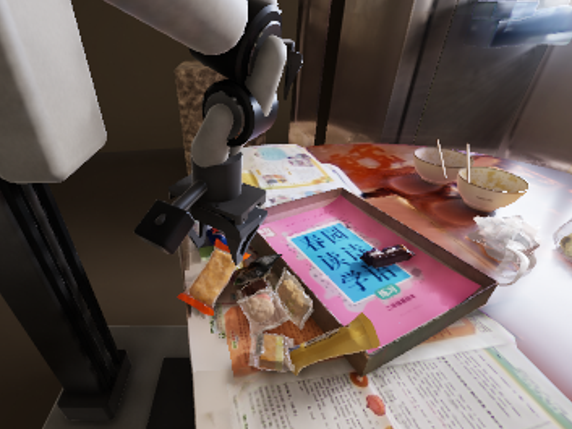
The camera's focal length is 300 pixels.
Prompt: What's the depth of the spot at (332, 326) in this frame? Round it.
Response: 37 cm.

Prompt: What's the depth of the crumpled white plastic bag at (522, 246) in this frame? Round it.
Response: 51 cm.

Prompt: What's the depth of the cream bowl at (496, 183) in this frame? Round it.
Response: 72 cm.

